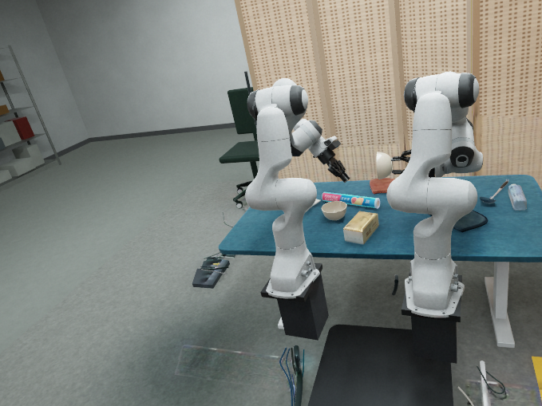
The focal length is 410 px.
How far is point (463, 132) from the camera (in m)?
1.556
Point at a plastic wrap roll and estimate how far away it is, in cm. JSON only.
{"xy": [360, 199], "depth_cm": 196.2}
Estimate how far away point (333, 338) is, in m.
1.870
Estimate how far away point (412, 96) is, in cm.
124.6
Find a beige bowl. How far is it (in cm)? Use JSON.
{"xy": [333, 214], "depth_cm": 185.4}
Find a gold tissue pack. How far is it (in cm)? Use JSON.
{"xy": [362, 219], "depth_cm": 172.3}
